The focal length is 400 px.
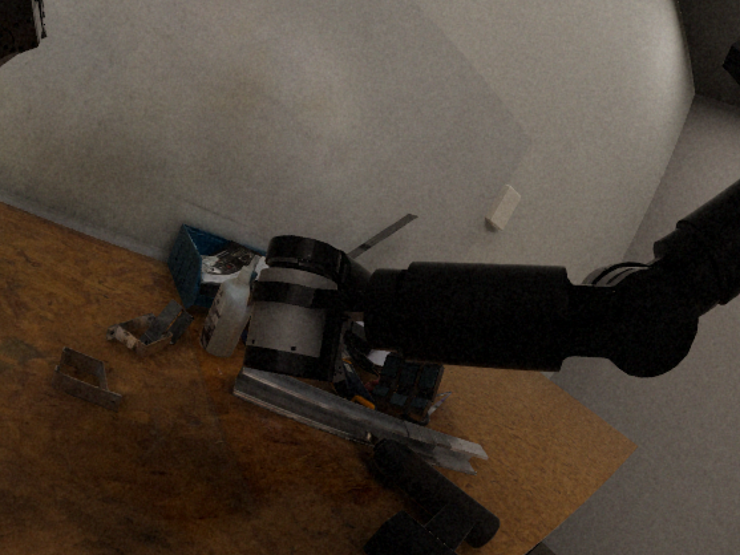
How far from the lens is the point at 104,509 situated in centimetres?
19.7

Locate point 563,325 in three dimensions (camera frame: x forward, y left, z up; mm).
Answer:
(245, -129, -33)

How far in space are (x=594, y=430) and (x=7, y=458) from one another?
57.83 inches

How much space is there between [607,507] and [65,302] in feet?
7.456

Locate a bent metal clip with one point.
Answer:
[73, 387]

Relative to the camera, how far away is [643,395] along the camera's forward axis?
1630 millimetres

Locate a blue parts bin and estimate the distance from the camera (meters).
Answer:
[184,256], 0.571 meters

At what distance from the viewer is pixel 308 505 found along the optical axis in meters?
0.318

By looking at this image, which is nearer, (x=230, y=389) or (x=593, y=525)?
(x=230, y=389)

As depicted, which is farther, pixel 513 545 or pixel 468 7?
pixel 468 7

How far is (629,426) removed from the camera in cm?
163.4

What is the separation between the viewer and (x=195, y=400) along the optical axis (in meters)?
0.369

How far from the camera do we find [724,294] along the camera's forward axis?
0.234m

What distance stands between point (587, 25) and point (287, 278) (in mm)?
1246

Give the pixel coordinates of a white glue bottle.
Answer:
(214, 335)

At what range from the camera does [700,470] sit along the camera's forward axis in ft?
4.246

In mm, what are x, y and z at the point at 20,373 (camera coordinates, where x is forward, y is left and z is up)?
(239, 292, -81)

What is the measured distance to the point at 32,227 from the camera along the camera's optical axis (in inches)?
17.01

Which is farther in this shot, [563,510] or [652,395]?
[652,395]

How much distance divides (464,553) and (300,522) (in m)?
0.183
